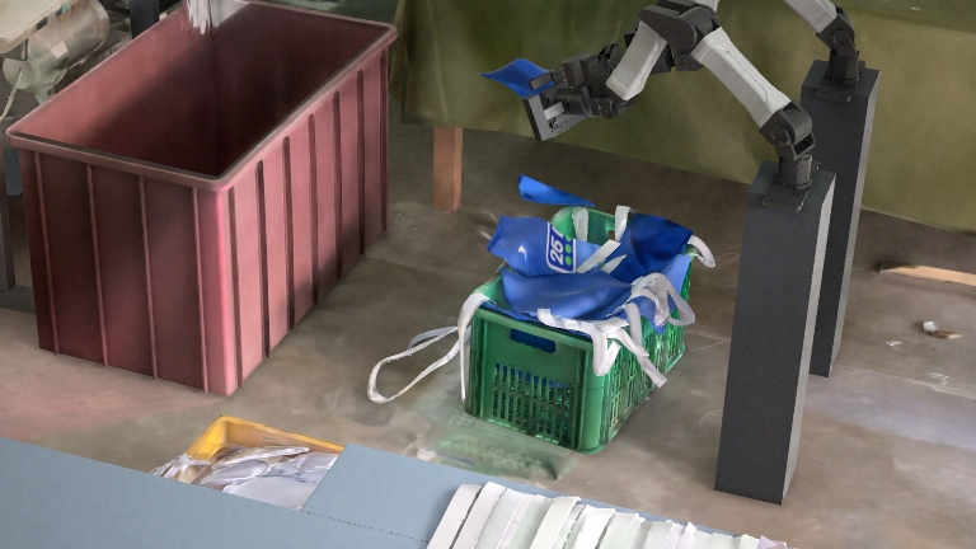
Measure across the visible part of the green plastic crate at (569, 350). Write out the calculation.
Physical size ~ 39.1 cm
Edge pixels: (469, 364), (639, 405)
Apparent size = sqrt((639 - 469)**2 + (405 - 364)**2) = 175 px
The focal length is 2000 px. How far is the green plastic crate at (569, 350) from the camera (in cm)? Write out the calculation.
Depth = focal length * physical size / apparent size = 2000 * 39.1 / 175 = 446.9 cm
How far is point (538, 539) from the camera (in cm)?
263.2
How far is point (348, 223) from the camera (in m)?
4.708
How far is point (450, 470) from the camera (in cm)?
278.3
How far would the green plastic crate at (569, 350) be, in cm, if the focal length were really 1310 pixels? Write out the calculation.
Depth = focal length * physical size / apparent size = 1310 * 39.1 / 175 = 292.7 cm
